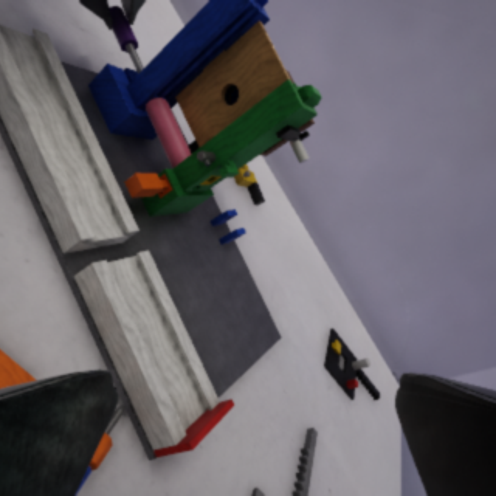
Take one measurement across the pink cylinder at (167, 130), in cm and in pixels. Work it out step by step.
True size ≈ 7.0 cm
Opposite edges: (153, 99), (182, 160)
Apparent size = √((182 − 153)² + (160 − 99)²) = 68 px
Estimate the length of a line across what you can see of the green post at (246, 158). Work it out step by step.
True size ≈ 15.1 cm
Opposite edges: (206, 190), (319, 102)
Apparent size = √((319 − 206)² + (190 − 102)²) = 143 px
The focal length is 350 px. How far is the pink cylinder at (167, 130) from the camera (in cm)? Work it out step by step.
Depth = focal length × true size ÷ apparent size = 350 × 7.0 ÷ 68 = 36.0 cm
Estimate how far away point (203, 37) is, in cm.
31.2
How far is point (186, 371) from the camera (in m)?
0.295
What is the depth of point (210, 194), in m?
0.387
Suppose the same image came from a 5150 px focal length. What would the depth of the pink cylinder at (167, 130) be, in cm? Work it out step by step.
Depth = focal length × true size ÷ apparent size = 5150 × 7.0 ÷ 68 = 530.1 cm
